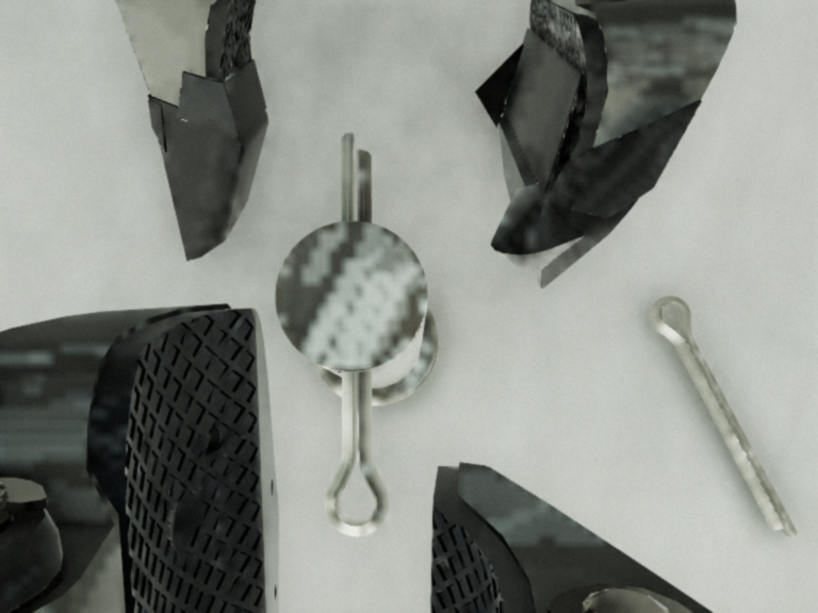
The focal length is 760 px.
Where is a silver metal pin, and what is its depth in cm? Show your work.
Position in the image: (345, 316)
Edge pixels: (308, 358), (419, 262)
Size in pixels = sqrt((419 - 308)**2 + (358 - 262)**2) = 147 px
Real size ~ 1.9 cm
Depth = focal length * real size / size in pixels = 760 * 1.9 / 147 = 9.8 cm
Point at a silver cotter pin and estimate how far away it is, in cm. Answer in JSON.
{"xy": [355, 430], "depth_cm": 10.0}
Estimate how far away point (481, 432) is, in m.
0.160
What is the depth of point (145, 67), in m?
0.113
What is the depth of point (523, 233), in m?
0.098
